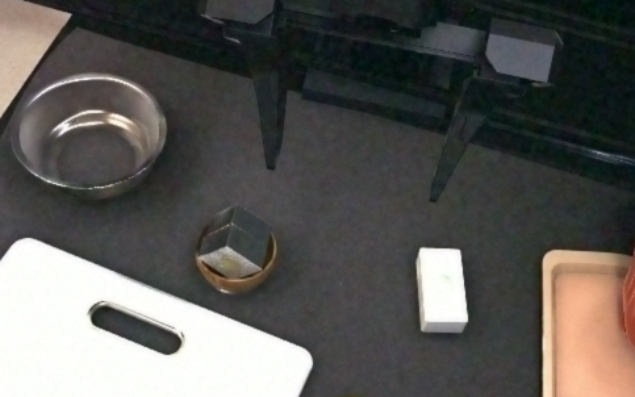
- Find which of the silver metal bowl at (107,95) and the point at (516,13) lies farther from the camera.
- the point at (516,13)
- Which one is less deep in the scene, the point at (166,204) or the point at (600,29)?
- the point at (166,204)
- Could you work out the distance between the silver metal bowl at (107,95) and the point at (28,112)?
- 7.3 cm
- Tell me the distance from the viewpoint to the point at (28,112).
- 79.3 cm
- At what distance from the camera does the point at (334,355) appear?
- 72.7 cm
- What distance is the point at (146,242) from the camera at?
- 77.6 cm
